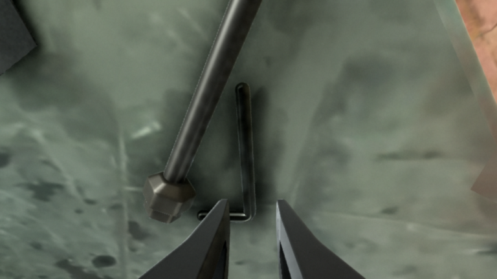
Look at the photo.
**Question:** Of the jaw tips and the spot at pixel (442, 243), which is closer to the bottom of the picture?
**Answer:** The spot at pixel (442, 243).

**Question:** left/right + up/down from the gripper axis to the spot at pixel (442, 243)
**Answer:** 9.6 cm right and 3.9 cm down.

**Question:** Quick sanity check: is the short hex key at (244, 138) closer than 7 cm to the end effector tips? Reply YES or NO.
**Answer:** YES.

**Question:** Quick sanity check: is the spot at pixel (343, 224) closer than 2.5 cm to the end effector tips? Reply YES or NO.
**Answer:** NO.

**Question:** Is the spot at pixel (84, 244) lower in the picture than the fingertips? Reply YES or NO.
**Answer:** YES.

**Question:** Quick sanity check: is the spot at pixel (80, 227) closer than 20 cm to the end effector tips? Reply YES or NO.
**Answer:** YES.

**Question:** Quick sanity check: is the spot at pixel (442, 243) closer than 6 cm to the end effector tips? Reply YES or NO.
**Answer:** NO.

